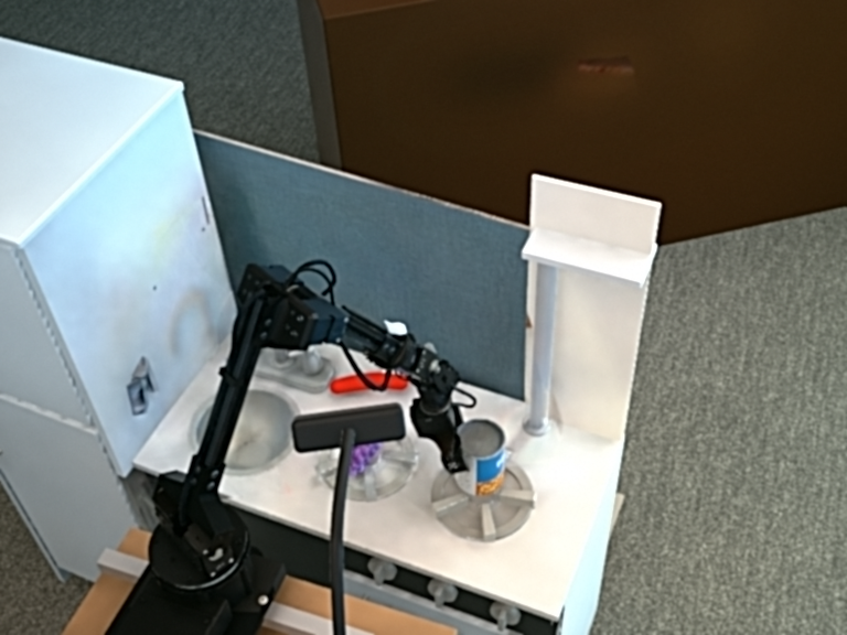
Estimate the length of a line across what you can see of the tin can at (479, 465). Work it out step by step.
Physical size ≈ 10.0 cm
Opposite edges: (479, 495), (481, 417)
Apparent size = sqrt((481 - 479)^2 + (495 - 417)^2) = 78 px
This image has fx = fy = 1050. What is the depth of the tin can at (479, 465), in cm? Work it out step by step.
Depth = focal length * physical size / apparent size = 1050 * 10.0 / 78 = 134.6 cm
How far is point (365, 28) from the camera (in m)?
1.799
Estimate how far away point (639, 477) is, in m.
1.966
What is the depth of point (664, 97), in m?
2.075
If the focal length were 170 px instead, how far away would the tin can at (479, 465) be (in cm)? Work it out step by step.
Depth = focal length * physical size / apparent size = 170 * 10.0 / 78 = 21.8 cm
